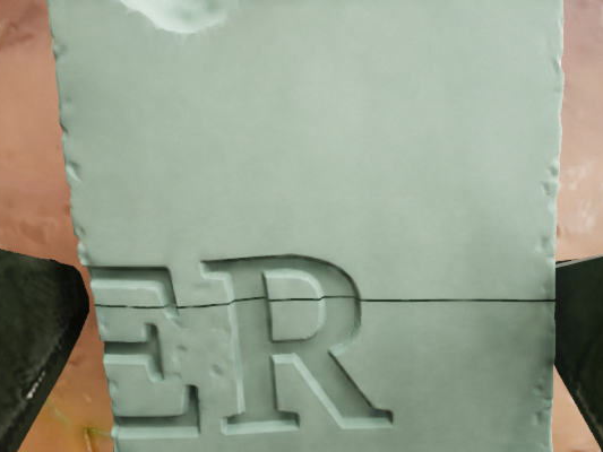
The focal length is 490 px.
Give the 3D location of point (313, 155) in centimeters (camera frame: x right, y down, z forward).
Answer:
(0.2, -1.1, 7.6)

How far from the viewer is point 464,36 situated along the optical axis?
0.072m

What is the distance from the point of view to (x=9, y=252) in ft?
0.231

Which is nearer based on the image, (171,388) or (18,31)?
(171,388)

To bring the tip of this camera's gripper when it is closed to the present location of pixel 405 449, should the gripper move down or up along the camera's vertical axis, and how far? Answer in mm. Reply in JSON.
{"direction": "down", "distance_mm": 34}

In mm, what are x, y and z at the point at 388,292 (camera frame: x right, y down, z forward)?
(14, 11, 80)

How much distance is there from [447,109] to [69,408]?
161mm

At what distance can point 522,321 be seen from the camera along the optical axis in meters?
0.080

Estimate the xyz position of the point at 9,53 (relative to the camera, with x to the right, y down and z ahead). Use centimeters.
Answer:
(-8.8, -5.2, 14.8)

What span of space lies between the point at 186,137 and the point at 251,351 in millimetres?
37

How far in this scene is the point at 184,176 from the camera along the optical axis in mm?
77

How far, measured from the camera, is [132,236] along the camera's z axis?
0.079 metres

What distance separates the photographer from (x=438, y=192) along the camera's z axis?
0.252ft

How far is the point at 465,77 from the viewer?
7.3 cm

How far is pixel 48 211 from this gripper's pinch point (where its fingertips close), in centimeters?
10.7

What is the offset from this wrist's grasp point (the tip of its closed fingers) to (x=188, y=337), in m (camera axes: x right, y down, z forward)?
(-0.019, 0.013, -0.006)

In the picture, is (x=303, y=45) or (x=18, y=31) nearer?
(x=303, y=45)

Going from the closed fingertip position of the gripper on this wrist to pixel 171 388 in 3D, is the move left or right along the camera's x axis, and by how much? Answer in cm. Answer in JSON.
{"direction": "left", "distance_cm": 2.3}

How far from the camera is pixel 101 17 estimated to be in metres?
0.073

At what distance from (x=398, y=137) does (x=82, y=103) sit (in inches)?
1.92

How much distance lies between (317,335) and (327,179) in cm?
2.7

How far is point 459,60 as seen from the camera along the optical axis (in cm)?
7.3

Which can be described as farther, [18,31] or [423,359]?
[18,31]

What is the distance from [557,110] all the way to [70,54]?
0.074 m

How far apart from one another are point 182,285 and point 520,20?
0.217 ft
